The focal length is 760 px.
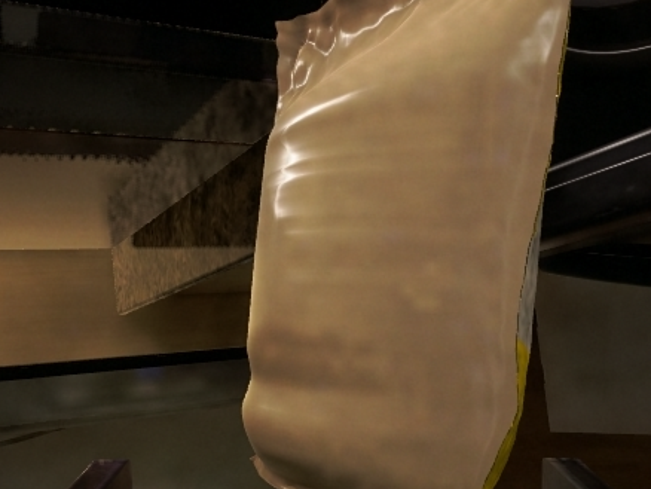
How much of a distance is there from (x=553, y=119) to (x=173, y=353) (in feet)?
3.308

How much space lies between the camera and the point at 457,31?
324mm

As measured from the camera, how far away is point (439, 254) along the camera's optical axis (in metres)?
0.312

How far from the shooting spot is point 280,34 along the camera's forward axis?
18.62 inches

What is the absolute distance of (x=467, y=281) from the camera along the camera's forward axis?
0.308 meters

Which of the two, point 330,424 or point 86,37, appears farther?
point 86,37

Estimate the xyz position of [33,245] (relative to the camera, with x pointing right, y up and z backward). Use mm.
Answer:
(-394, -3, -1028)

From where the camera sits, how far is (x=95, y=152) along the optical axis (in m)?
0.685

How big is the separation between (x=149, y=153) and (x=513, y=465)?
119.3cm

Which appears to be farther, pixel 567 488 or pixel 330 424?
pixel 330 424

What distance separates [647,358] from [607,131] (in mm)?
951

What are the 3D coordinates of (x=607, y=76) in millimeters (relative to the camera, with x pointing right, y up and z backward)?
(119, 71, -332)

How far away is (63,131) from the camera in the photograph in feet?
2.063

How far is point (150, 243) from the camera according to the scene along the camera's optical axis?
1015 mm

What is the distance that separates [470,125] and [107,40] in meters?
0.299

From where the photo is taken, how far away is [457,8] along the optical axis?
1.138 feet
